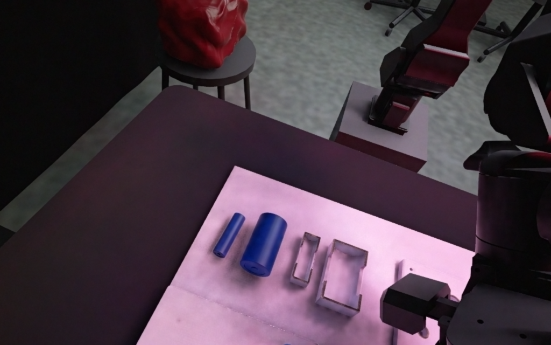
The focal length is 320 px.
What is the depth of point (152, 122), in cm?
44.1
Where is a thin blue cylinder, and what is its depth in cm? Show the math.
Pixel: (223, 248)
Opposite edges: (217, 256), (241, 214)
Size in the image = sqrt((241 - 217)**2 + (256 - 214)**2) = 48 px
Physical size ~ 5.2 cm
Depth = focal length * physical size / size in the image = 320 * 5.2 / 48 = 34.7 cm
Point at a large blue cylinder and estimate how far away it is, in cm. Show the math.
Pixel: (263, 232)
Opposite edges: (252, 274), (276, 214)
Size in the image = sqrt((276 - 252)**2 + (274 - 214)**2) = 65 px
Physical size ~ 6.5 cm
Depth = focal length * physical size / size in the image = 320 * 6.5 / 65 = 32.0 cm
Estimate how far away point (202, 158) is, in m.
0.417
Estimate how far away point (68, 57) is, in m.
1.108
